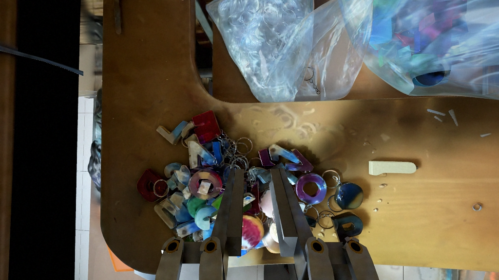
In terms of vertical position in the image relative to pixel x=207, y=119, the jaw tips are further down.
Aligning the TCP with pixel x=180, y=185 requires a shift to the left.
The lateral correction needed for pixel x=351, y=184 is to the right.
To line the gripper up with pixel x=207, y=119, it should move 2.7 in to the left and 0.9 in up.
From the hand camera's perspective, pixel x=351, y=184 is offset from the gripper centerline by 2.1 in down.
